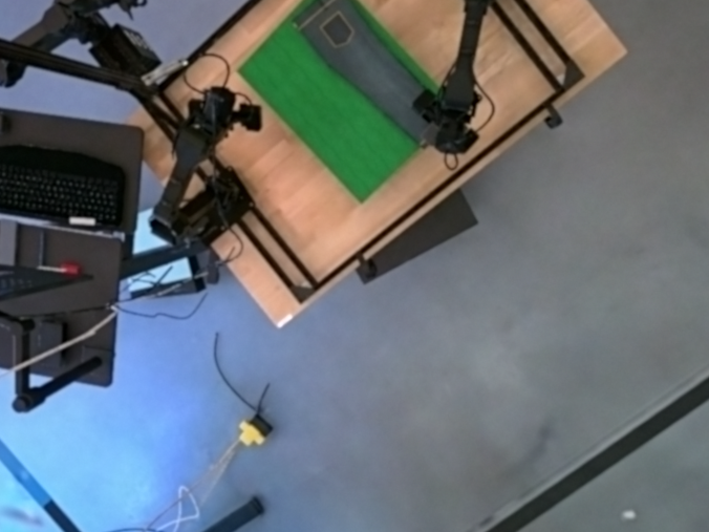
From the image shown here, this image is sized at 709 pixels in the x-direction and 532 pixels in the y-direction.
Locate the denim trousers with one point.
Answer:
(348, 57)

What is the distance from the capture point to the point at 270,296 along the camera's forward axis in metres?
1.988

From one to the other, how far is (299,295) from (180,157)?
62.9 cm

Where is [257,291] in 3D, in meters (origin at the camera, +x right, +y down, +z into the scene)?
(-0.290, 0.075, 1.991)

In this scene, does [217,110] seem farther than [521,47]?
No

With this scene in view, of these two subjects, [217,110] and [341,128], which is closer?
[217,110]

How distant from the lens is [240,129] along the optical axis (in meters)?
1.927

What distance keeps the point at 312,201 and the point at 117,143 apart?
0.584 m

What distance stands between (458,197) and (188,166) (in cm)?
105.8

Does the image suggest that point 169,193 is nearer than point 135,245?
Yes

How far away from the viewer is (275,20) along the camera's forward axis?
187.0cm

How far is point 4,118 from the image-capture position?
1935 mm

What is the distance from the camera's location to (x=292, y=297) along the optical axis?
198.0 centimetres

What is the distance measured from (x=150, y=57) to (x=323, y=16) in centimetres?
58.2

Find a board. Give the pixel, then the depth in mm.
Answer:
[335, 125], 1797 mm

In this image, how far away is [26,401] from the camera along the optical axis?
1.565m

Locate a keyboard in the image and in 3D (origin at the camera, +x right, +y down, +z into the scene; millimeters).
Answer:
(88,183), at (-773, -241, 1935)

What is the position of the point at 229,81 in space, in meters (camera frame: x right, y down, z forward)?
(-0.358, -0.528, 1.911)

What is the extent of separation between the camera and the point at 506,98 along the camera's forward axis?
1.821 metres

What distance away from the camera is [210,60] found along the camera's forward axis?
1909 millimetres
